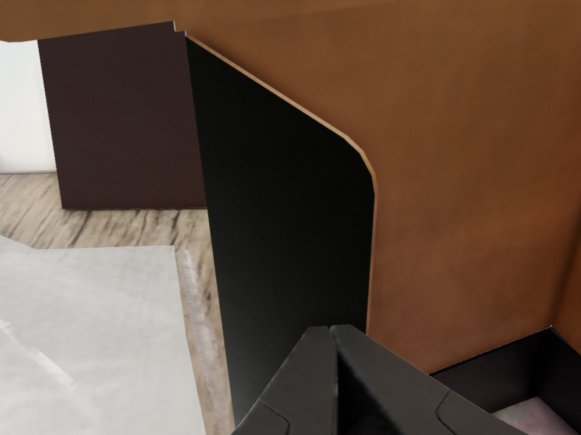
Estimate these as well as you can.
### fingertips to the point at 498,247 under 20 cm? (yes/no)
Yes.

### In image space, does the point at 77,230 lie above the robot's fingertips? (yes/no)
Yes.

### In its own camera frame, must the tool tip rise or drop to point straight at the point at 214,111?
Up.

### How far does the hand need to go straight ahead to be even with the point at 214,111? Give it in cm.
3.2 cm.

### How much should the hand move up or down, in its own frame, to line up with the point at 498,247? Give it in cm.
1.2 cm down.

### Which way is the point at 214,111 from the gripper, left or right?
Left.

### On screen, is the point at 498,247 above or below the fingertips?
Above.

